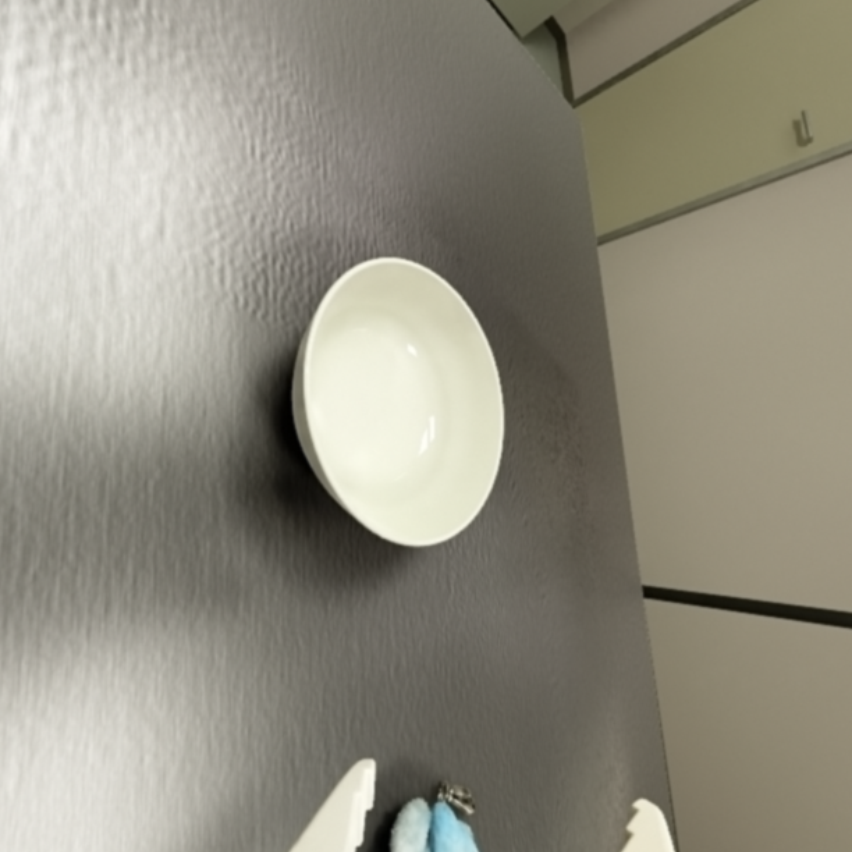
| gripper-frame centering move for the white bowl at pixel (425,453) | right by 0.4 cm and up by 9.1 cm |
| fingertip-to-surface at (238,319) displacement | left by 8.5 cm, up by 15.7 cm and forward by 5.3 cm |
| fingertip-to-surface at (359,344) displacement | left by 3.3 cm, up by 15.2 cm and forward by 9.0 cm |
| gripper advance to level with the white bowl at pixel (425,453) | 11.4 cm |
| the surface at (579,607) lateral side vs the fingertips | right |
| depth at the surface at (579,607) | 40.6 cm |
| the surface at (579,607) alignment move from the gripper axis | right by 14.7 cm and down by 5.7 cm |
